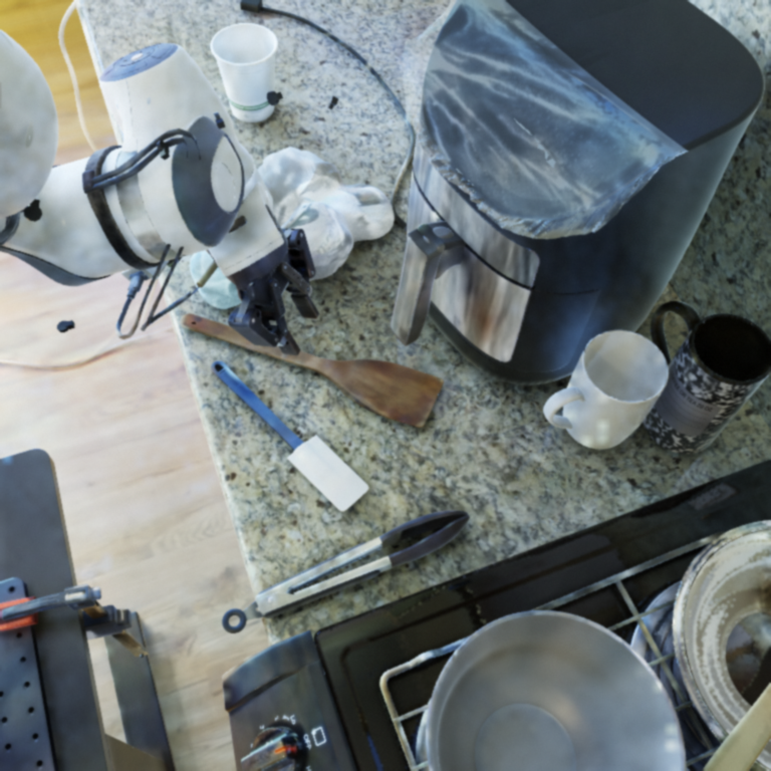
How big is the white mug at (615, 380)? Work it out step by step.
Physical span ≈ 13.7 cm
Endpoints: (575, 439), (646, 338)
Apparent span = sqrt((646 - 575)^2 + (439 - 338)^2) = 123 px
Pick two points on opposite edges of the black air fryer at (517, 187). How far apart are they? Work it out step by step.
Physical span ≈ 29.6 cm
Endpoints: (409, 183), (712, 197)
Apparent span = sqrt((712 - 409)^2 + (197 - 183)^2) = 303 px
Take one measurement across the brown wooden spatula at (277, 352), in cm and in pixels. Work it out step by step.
Physical span ≈ 32.3 cm
Endpoints: (180, 320), (433, 404)
Apparent span = sqrt((433 - 180)^2 + (404 - 320)^2) = 267 px
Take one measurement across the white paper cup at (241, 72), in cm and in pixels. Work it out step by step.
Physical span ≈ 7.4 cm
Endpoints: (220, 72), (274, 72)
Apparent span = 274 - 220 = 54 px
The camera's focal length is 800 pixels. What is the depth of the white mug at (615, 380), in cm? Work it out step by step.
Depth = focal length * physical span / apparent span = 800 * 13.7 / 123 = 89.1 cm
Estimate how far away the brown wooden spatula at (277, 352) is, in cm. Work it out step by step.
Depth = focal length * physical span / apparent span = 800 * 32.3 / 267 = 96.8 cm
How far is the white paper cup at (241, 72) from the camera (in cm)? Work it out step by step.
Depth = focal length * physical span / apparent span = 800 * 7.4 / 54 = 109.6 cm
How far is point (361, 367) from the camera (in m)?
0.944
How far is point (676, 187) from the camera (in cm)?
69.7
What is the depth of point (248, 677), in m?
0.768
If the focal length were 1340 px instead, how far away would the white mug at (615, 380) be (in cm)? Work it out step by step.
Depth = focal length * physical span / apparent span = 1340 * 13.7 / 123 = 149.3 cm
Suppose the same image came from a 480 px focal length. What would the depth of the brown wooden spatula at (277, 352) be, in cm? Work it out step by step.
Depth = focal length * physical span / apparent span = 480 * 32.3 / 267 = 58.1 cm
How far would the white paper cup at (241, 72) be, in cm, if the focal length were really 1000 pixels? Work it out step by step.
Depth = focal length * physical span / apparent span = 1000 * 7.4 / 54 = 137.0 cm
